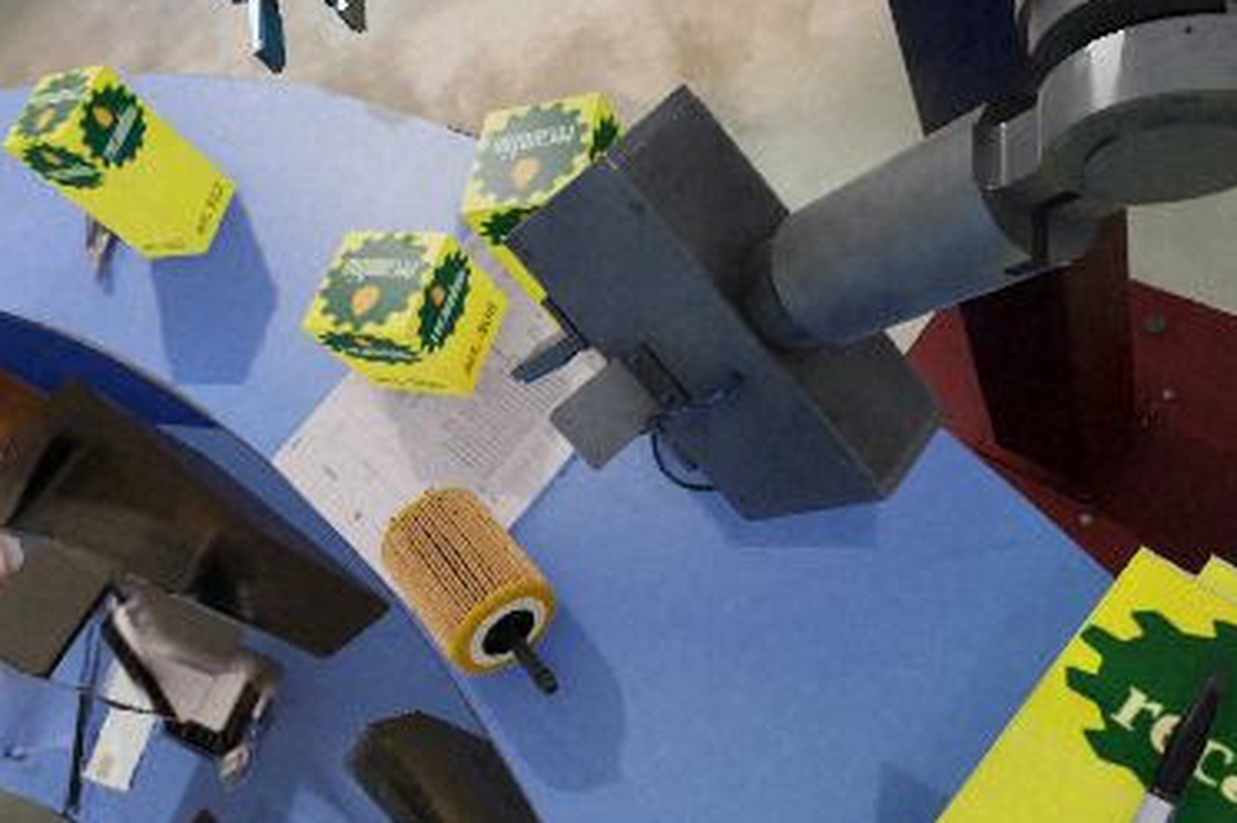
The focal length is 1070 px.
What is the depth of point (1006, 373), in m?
1.250
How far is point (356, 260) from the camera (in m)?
0.696
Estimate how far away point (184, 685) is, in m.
1.160
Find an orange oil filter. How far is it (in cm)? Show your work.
Location: (465, 575)
Edge pixels: (408, 506), (554, 690)
Span in the image = √((554 - 408)² + (690 - 506)²) = 235 px
Physical span ≈ 13.3 cm
Distance from the camera = focal length · physical span / span in the image = 1070 · 13.3 / 235 = 60.6 cm
